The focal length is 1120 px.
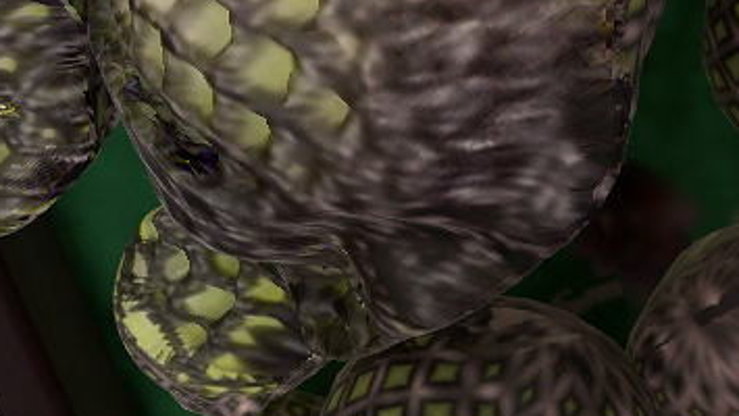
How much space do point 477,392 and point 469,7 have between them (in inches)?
3.70

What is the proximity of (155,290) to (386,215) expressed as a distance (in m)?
0.087

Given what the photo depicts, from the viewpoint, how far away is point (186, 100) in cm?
15.2

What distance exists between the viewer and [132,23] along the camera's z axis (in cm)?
15.0

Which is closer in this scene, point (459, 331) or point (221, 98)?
point (221, 98)

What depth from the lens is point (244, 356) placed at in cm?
22.8

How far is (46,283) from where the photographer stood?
0.919ft

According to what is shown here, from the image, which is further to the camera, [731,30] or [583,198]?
[731,30]

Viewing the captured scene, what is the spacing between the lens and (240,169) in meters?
0.154

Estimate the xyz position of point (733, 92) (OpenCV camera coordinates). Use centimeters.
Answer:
(7.7, -2.4, 24.4)

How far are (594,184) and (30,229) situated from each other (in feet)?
0.578

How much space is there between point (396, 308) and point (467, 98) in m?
0.043

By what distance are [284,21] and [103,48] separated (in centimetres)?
4.4

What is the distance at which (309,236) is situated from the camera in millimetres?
170

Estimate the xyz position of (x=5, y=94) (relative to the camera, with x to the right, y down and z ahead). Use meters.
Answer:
(-0.060, -0.019, 0.182)

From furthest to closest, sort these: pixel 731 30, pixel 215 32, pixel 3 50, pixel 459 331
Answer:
1. pixel 731 30
2. pixel 459 331
3. pixel 3 50
4. pixel 215 32

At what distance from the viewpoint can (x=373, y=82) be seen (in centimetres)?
13.8

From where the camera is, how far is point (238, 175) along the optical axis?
156 mm

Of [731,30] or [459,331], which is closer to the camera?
[459,331]

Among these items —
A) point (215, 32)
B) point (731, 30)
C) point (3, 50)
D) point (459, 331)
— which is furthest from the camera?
point (731, 30)

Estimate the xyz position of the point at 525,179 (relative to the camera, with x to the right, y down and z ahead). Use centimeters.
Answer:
(2.1, -0.4, 15.2)

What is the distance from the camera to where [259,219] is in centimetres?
15.8
